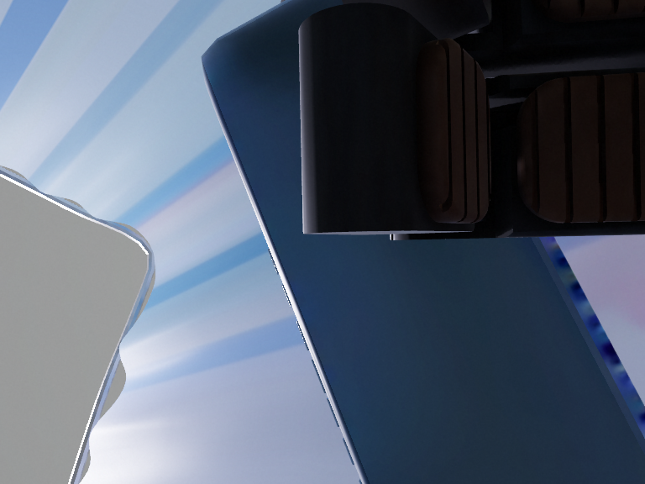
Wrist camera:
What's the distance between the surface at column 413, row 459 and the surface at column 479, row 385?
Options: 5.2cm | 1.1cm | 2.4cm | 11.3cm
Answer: 2.4cm
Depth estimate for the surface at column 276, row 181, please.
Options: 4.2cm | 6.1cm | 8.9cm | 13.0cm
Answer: 13.0cm
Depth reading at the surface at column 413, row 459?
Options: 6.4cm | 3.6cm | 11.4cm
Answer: 11.4cm
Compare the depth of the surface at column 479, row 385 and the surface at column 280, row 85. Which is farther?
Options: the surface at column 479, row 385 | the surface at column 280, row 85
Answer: the surface at column 280, row 85
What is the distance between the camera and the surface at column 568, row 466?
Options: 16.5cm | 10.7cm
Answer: 10.7cm
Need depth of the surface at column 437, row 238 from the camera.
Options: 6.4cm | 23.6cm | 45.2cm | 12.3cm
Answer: 6.4cm
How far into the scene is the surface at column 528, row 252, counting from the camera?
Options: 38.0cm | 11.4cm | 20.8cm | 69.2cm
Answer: 11.4cm
